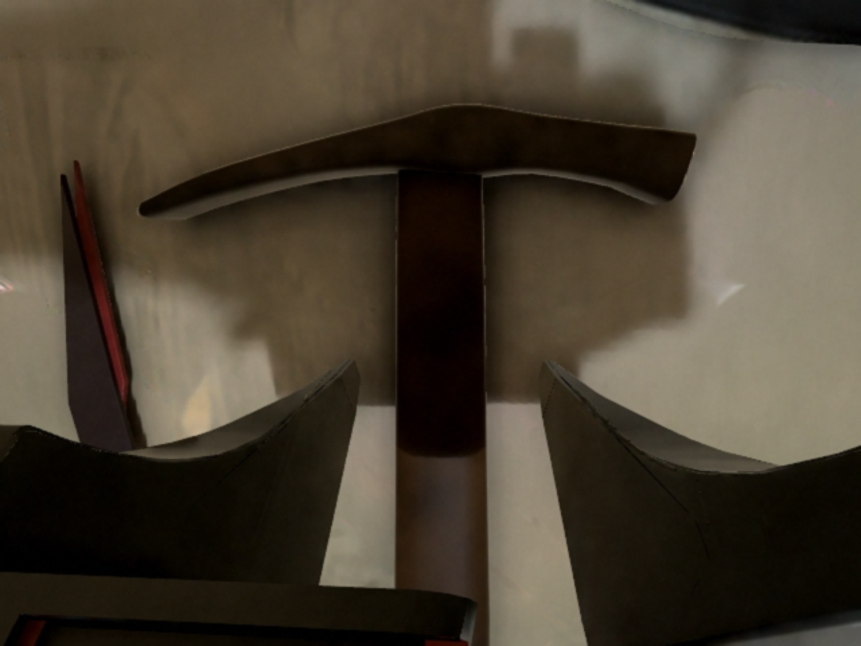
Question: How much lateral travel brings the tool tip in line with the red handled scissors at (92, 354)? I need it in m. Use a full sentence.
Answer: The off-center distance of the red handled scissors at (92, 354) from the gripper centerline is 0.129 m to the left.

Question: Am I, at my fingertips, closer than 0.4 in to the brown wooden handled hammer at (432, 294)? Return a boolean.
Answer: false

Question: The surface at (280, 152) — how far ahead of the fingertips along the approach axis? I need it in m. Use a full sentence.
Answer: Counting only the direction the gripper points, the surface at (280, 152) is ahead of the jaw tips by 0.035 m.

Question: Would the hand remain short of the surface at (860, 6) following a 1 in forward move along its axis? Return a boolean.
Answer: true

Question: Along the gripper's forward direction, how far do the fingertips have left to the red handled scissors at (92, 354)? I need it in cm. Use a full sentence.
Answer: Ignoring sideways offset, the red handled scissors at (92, 354) is ahead of the fingertips along the tool axis by 0.6 cm.

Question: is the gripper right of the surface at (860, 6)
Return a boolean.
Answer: false

